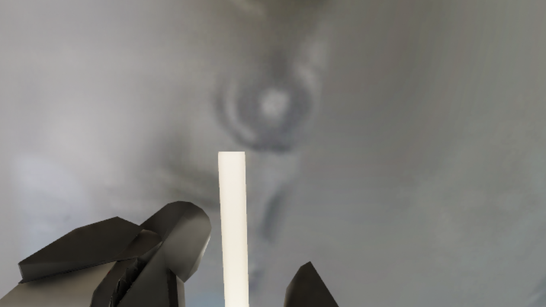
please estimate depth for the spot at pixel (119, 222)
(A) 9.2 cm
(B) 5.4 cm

A

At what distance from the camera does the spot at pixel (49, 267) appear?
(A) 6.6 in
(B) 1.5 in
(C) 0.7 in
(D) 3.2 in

D

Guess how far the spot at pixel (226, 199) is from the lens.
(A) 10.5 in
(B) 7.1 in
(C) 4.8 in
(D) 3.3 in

C

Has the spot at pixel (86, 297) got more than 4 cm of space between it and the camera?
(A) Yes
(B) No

A

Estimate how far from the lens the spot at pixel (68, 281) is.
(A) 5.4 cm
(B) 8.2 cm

B

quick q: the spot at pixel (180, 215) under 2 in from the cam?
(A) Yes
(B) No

B

